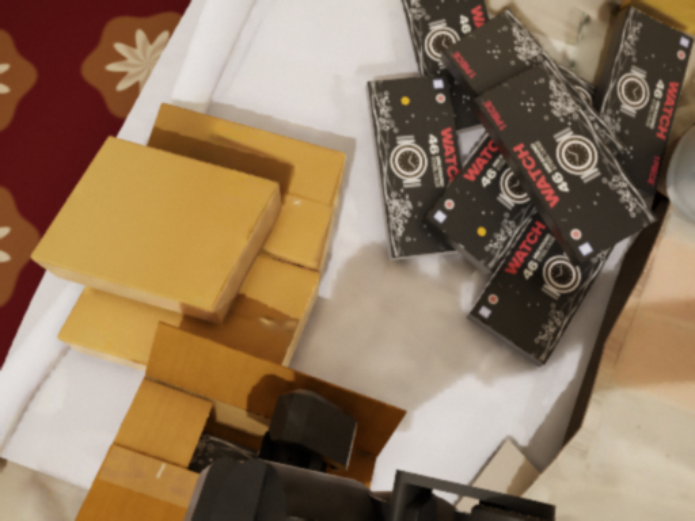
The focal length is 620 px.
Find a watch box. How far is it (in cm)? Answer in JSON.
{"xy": [531, 101], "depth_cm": 58.1}
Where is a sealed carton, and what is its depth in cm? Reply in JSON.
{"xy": [207, 238], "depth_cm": 49.4}
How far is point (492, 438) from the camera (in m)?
0.567
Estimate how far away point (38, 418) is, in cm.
54.2
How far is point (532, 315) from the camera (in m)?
0.592
